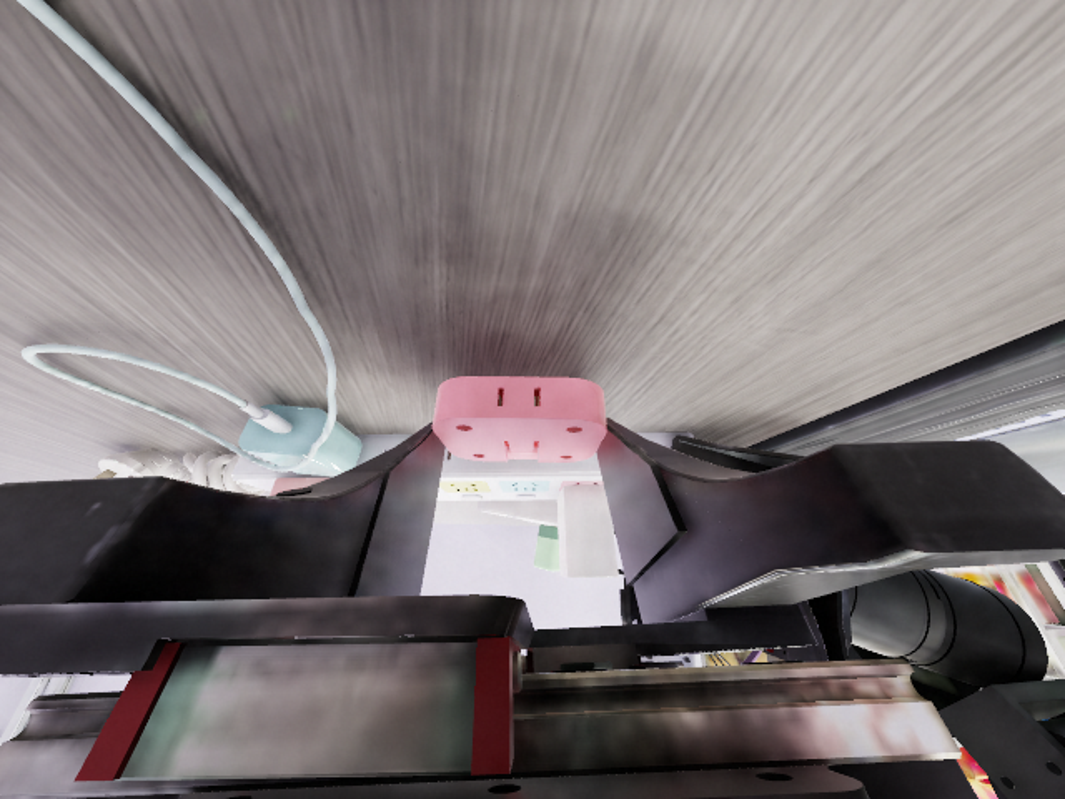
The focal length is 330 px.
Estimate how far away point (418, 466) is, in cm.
11.4
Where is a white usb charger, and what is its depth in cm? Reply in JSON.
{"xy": [591, 515], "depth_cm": 21.5}
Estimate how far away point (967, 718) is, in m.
0.163
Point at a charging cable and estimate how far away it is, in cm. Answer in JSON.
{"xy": [205, 173], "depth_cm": 7.4}
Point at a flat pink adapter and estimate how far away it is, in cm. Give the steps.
Position in the image: (471, 430)
Opposite edges: (434, 417), (605, 421)
Span in the image = sqrt((605 - 434)**2 + (421 - 417)**2) = 171 px
Actual span ~ 5.9 cm
Distance = focal length * actual span / span in the image = 330 * 5.9 / 171 = 11.4 cm
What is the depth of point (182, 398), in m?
0.178
